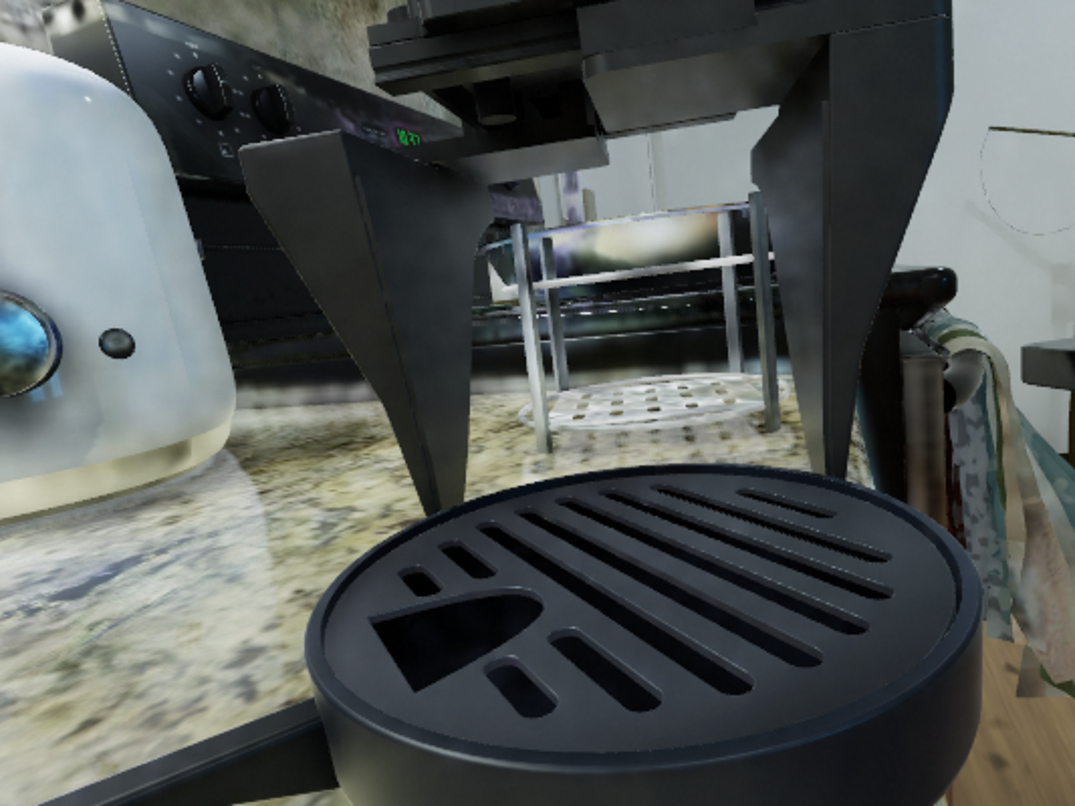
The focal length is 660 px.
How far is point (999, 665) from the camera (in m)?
1.488
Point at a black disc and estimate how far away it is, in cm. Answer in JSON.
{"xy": [721, 792], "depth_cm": 5.4}
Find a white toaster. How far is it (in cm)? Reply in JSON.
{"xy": [49, 283], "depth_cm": 25.9}
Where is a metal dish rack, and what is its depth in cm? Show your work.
Position in the image: (591, 420)
Opposite edges: (524, 342), (772, 311)
Size in the image = √((772 - 524)² + (342 - 311)²) = 250 px
Actual size ≈ 10.1 cm
Depth = focal length × actual size / size in the image = 660 × 10.1 / 250 = 26.7 cm
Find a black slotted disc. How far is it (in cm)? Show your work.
Position in the image: (912, 555)
Opposite edges: (324, 639), (955, 587)
Size in the image = √((955 - 324)² + (639 - 587)²) = 633 px
Actual size ≈ 7.8 cm
Depth = focal length × actual size / size in the image = 660 × 7.8 / 633 = 8.1 cm
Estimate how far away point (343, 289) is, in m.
0.122
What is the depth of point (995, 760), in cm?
121.8
